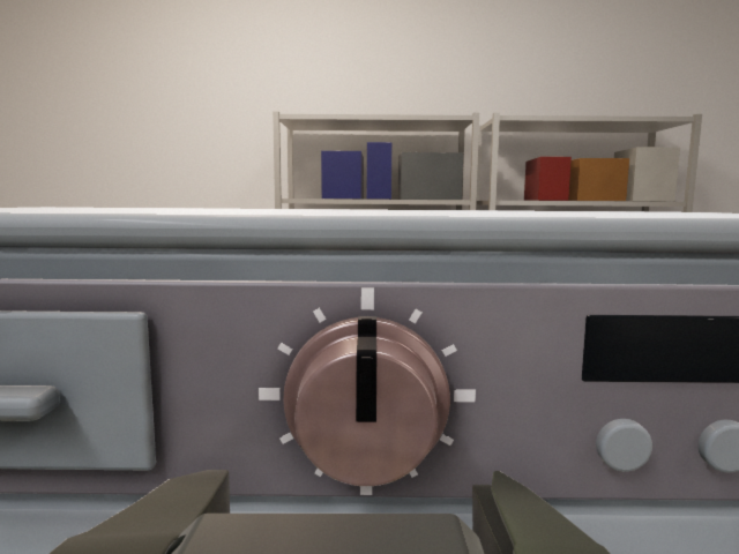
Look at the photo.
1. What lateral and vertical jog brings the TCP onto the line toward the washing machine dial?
The move is 0.01 metres right and 0.01 metres up.
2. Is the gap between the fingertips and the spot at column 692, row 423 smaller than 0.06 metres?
Nope
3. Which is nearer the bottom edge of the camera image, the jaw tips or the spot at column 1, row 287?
The jaw tips are closer to the bottom edge than the spot at column 1, row 287.
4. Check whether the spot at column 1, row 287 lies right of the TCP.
Nope
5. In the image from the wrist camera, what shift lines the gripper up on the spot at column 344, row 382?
The move is 0.00 metres left and 0.02 metres up.
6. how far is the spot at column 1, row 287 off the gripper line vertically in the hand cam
You need 0.04 metres up.
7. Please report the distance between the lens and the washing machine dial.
Roughly 0.13 metres from the viewpoint.
